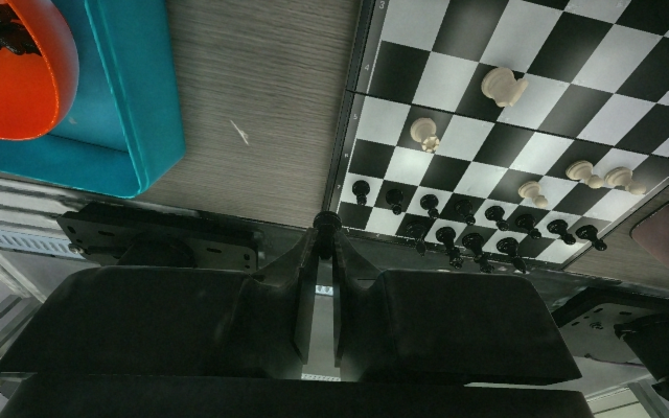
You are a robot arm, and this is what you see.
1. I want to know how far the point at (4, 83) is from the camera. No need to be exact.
7 inches
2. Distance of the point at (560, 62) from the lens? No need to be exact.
6 inches
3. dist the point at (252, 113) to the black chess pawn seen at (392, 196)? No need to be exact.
5 inches
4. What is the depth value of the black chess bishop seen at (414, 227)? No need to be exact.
10 inches
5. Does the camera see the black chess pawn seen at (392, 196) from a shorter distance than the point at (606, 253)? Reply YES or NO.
YES
